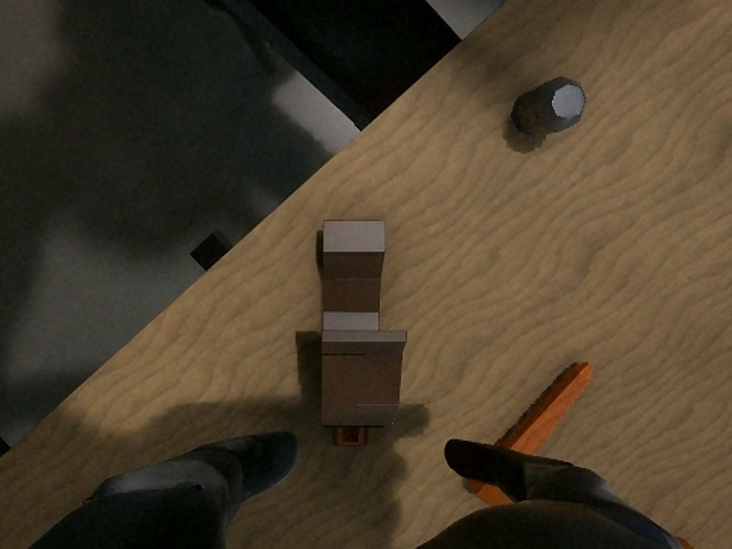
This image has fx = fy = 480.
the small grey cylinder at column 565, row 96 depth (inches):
6.2
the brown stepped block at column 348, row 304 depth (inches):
7.3
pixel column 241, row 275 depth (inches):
7.3
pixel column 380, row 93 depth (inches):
14.0
